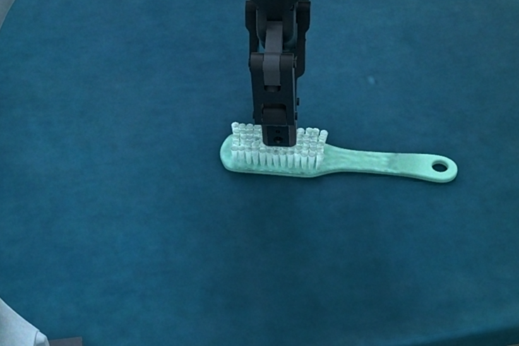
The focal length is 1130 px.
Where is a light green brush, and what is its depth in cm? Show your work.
Position in the image: (301, 161)
Edges: (221, 146), (454, 162)
Size in the image = sqrt((454 - 221)**2 + (162 - 146)**2) = 234 px
Real size ~ 16.1 cm
Distance = focal length * real size / size in the image = 1130 * 16.1 / 234 = 77.7 cm
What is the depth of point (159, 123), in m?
0.81
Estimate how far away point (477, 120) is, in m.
0.81
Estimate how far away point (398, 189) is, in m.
0.77
